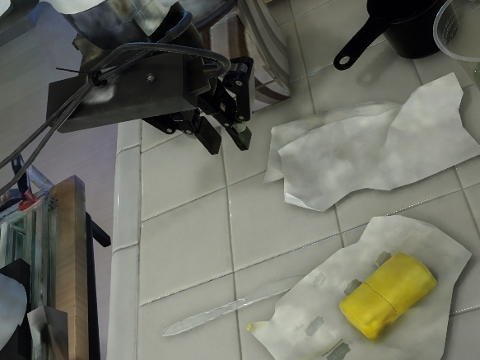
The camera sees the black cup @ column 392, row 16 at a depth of 76.7 centimetres.
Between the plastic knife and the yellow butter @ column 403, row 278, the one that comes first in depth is the yellow butter.
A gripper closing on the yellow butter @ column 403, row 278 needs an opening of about 4.0 centimetres.
